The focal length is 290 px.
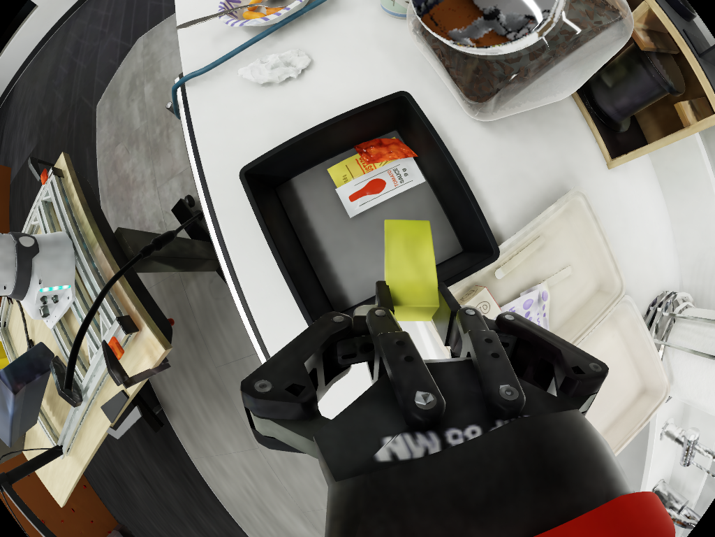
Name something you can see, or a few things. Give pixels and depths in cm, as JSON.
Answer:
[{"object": "crumpled white napkin", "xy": [288, 62], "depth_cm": 27.5}, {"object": "yellow packet", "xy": [339, 175], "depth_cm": 27.9}, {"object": "yellow block", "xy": [414, 265], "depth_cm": 16.8}, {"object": "black cylinder", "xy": [616, 96], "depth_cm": 21.2}, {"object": "red wrapper", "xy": [367, 150], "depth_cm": 27.6}, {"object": "sauce packet", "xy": [388, 175], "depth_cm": 27.6}]

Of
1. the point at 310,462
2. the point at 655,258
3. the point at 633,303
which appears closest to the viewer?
the point at 633,303

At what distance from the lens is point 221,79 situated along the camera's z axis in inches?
11.49

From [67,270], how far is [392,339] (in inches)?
24.83

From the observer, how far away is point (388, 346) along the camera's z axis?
3.77 inches

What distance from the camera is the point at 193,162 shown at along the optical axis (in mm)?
347

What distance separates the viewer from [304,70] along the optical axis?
0.287 m

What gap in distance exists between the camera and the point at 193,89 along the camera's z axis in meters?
0.294

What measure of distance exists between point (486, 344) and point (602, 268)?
0.290 meters

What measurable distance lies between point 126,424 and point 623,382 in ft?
2.855

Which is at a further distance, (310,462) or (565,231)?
(310,462)

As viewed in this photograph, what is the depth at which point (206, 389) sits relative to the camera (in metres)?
1.174

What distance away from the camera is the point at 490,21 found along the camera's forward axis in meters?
0.135

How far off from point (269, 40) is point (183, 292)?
3.908ft

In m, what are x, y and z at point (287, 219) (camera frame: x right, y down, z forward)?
(-0.070, -0.048, 0.283)

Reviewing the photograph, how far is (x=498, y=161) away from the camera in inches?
10.93

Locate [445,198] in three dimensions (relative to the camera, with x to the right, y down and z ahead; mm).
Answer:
(84, -66, 265)
